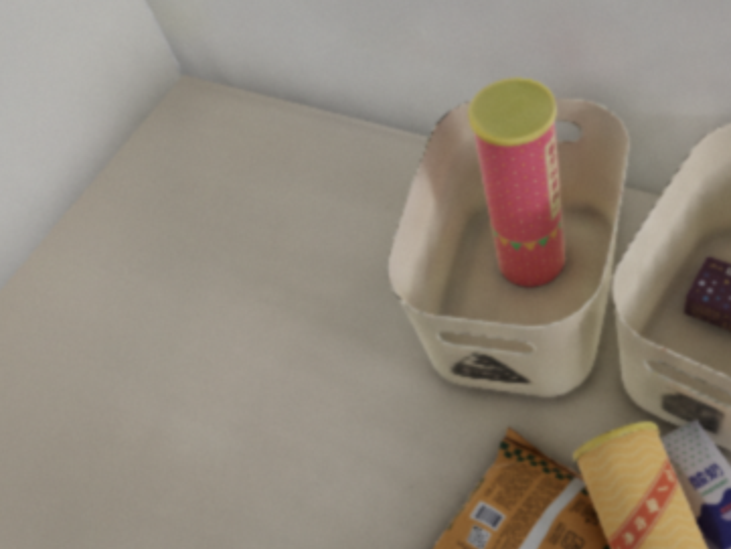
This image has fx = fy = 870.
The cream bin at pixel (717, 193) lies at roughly 30 in from the camera.
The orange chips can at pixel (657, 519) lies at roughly 23 in from the camera.
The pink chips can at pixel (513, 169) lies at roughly 27 in from the camera.
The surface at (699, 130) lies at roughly 30 in from the camera.
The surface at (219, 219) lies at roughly 39 in from the camera.
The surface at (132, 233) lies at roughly 40 in from the camera.
